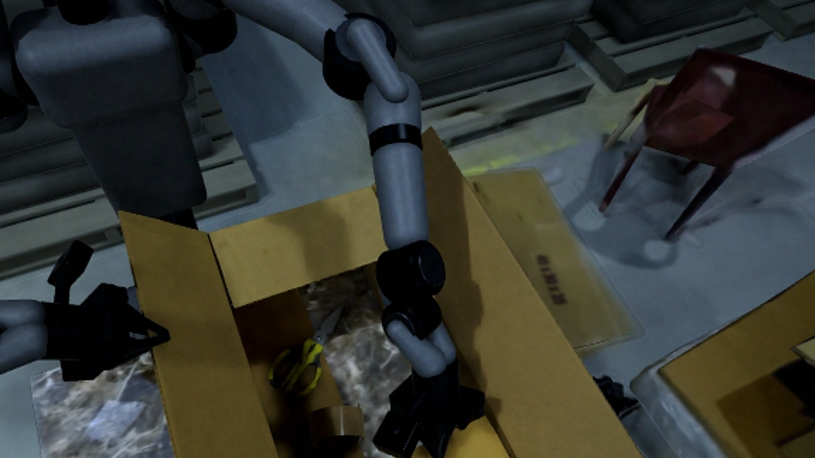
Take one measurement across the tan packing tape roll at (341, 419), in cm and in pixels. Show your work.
Real size ≈ 8.8 cm
Edges: (309, 429), (363, 423)
Apparent size = √((363 − 309)² + (429 − 423)²) = 54 px
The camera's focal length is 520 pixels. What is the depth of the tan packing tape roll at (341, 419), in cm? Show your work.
Depth = focal length × real size / apparent size = 520 × 8.8 / 54 = 84.7 cm
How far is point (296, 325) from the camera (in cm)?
101.4
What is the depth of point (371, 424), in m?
0.934
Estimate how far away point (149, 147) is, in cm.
85.3
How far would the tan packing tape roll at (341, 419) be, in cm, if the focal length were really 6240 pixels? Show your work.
Depth = focal length × real size / apparent size = 6240 × 8.8 / 54 = 1016.9 cm
